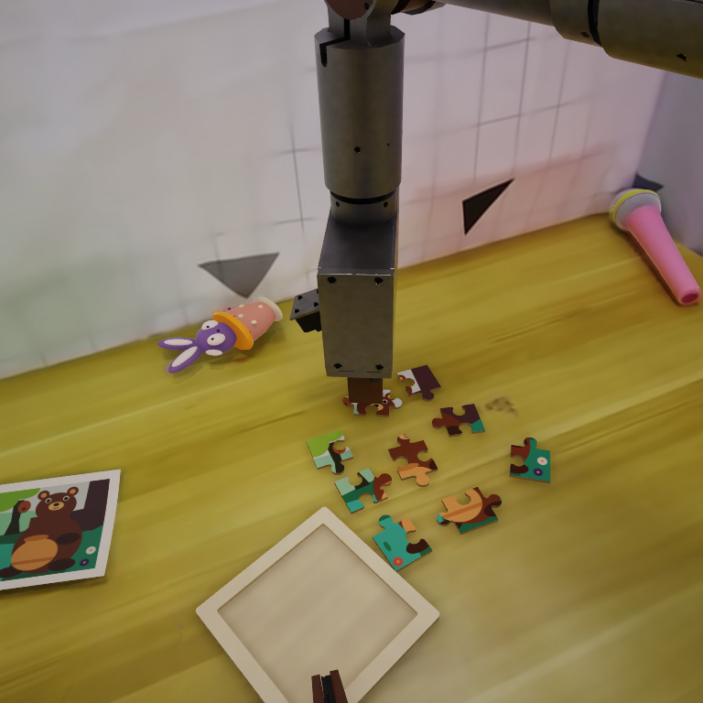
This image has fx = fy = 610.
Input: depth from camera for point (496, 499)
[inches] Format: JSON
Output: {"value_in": 17.0}
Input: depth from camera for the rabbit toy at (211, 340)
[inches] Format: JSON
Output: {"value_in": 20.9}
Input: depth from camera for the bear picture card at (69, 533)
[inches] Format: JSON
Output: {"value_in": 16.7}
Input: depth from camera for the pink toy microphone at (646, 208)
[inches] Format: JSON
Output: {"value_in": 26.0}
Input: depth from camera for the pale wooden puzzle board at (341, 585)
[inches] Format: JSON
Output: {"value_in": 15.3}
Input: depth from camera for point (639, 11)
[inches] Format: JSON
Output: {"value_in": 8.5}
